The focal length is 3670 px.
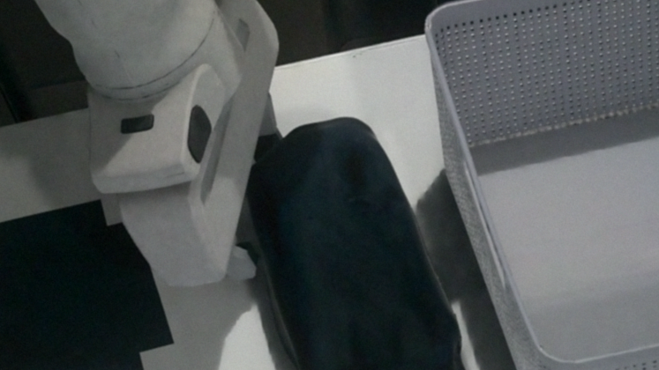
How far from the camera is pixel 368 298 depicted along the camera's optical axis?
216.6 centimetres

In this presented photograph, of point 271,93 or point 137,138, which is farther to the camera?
point 271,93

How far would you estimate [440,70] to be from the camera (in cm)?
218.1

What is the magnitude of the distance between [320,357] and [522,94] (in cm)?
24.1

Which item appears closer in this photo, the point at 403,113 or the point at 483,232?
the point at 483,232

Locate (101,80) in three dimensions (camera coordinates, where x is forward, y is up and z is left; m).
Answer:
(2.125, 0.060, 0.132)

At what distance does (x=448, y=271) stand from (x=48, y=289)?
0.245 m

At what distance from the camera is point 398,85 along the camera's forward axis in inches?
92.18

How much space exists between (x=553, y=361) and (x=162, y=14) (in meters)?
0.300

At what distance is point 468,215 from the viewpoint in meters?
2.220

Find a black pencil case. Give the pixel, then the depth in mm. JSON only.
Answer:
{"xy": [338, 309], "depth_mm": 2160}

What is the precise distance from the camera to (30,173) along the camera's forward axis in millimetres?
2309

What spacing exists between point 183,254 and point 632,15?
32.9 centimetres

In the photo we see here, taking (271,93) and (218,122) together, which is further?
(271,93)

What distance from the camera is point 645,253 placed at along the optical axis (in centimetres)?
223.4

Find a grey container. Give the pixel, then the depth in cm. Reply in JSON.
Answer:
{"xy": [656, 320], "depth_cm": 219.9}

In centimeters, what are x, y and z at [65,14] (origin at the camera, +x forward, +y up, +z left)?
(208.2, 9.7, 14.9)

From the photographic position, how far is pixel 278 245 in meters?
2.197

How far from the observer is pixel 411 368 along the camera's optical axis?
2146 mm
